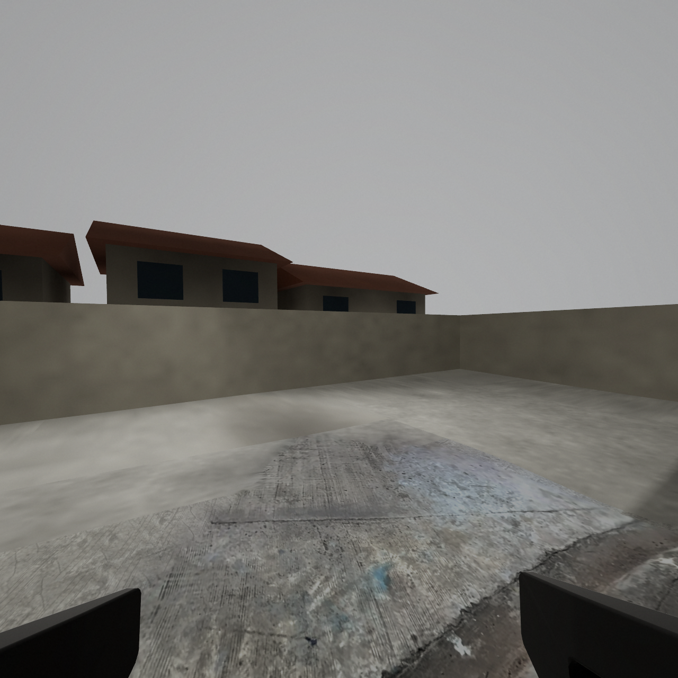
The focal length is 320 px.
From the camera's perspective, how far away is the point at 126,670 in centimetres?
6.4

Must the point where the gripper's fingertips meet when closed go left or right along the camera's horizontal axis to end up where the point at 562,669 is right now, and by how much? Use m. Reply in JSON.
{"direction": "right", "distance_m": 0.040}

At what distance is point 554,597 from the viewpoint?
0.057 m

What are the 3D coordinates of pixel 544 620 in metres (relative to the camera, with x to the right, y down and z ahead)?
(0.038, 0.052, 0.060)

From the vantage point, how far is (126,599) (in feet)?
0.208

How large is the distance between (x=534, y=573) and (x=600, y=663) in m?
0.018

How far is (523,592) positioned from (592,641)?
1.9cm

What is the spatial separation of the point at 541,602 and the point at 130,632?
0.080m

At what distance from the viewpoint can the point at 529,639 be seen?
0.065 m

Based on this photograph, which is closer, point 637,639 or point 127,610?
point 637,639

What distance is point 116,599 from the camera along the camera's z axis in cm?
6.1

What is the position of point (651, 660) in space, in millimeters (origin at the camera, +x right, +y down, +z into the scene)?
(39, 40, 40)

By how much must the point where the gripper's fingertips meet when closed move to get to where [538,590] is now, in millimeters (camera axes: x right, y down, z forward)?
(40, -10, -7)

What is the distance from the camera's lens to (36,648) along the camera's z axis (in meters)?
0.045

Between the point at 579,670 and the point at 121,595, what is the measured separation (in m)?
0.083

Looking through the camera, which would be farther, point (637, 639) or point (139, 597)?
point (139, 597)

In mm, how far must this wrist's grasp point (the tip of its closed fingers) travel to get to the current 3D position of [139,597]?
40

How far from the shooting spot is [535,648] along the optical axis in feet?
0.207

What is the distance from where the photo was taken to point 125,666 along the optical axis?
63mm

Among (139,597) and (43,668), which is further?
(139,597)

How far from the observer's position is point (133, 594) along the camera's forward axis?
66 millimetres

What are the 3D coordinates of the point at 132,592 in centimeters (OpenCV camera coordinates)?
(-4.2, 5.1, 6.5)
